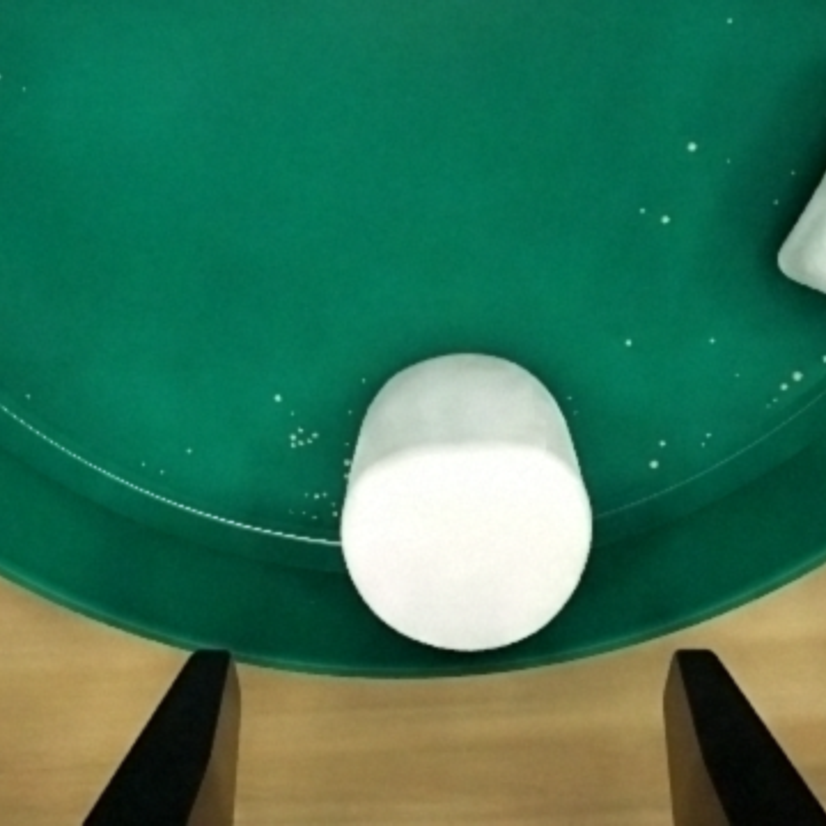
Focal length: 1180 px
> how far ahead of the gripper tips is pixel column 86, row 182 along its axis
Answer in inches. Round it. Write numbers in words.
Two inches.
> How far should you strafe to line up with pixel column 86, row 182? Answer in inches. Round it. Write numbers in words.
Left by two inches.
> Camera distance of the marshmallow at column 448, row 441? Answer in inches. Round it. Write numbers in words.
Five inches.
